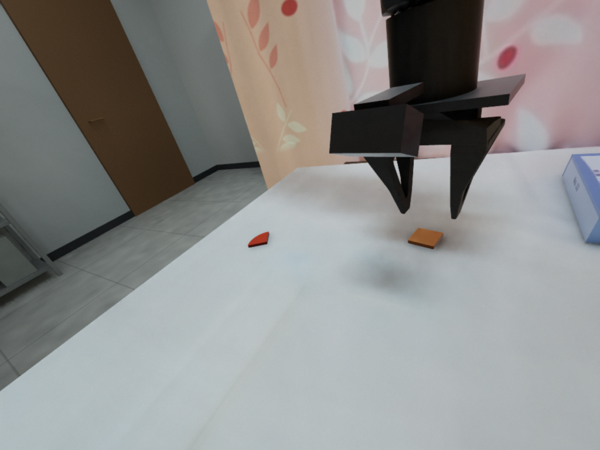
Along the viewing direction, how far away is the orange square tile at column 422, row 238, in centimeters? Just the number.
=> 25.9
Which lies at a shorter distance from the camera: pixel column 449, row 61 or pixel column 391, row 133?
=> pixel column 391, row 133
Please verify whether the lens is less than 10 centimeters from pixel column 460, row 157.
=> No
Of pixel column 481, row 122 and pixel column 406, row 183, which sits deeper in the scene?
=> pixel column 406, row 183
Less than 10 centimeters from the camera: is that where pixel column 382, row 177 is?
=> No
